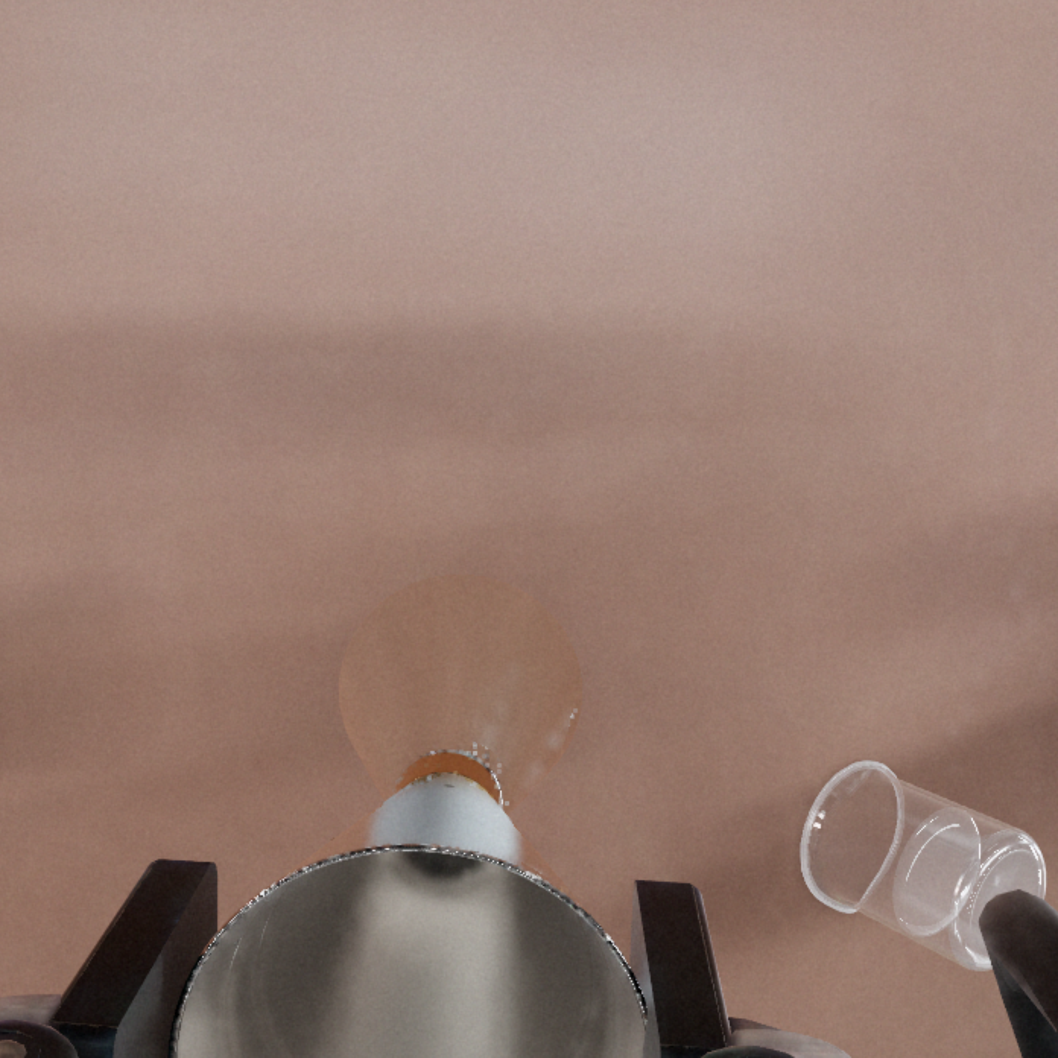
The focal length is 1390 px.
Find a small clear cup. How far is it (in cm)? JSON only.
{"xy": [886, 820], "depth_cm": 42.6}
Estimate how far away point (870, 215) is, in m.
0.42
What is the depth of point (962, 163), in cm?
44.0
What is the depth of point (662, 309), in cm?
37.8
